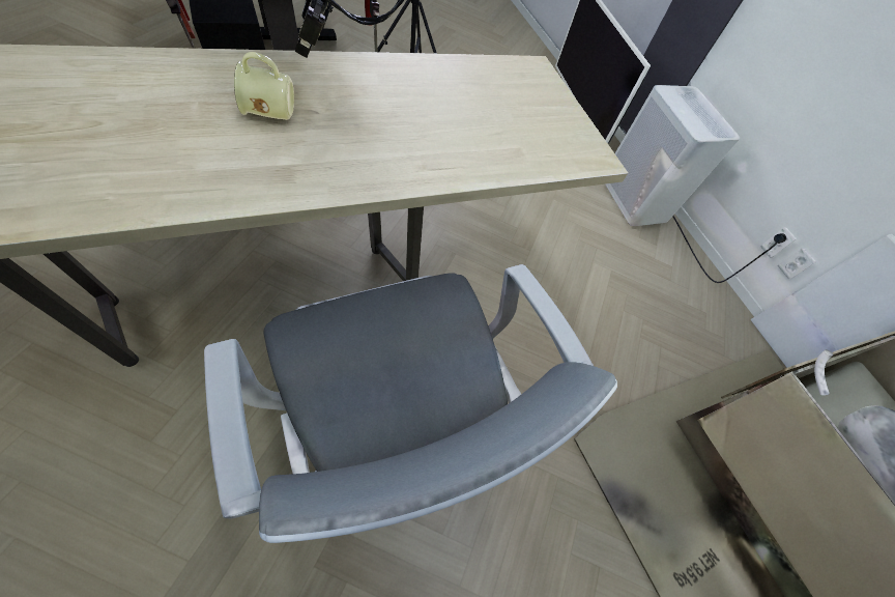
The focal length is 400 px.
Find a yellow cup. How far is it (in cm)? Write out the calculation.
Pixel: (267, 84)
Edges: (261, 115), (268, 57)
Size in pixels = sqrt((268 - 261)^2 + (115 - 57)^2) = 58 px
Real size: about 10.9 cm
Depth = focal length * real size / size in pixels = 400 * 10.9 / 58 = 75.2 cm
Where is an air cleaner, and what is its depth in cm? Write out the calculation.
Pixel: (661, 153)
Edges: (630, 127), (698, 186)
Size in pixels = sqrt((698 - 630)^2 + (186 - 127)^2) = 90 px
Real size: about 40.6 cm
Depth = focal length * real size / size in pixels = 400 * 40.6 / 90 = 180.4 cm
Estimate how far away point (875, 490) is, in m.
0.907
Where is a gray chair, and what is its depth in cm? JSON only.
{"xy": [416, 361], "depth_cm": 86.7}
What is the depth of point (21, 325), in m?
1.141
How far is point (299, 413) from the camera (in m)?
0.757
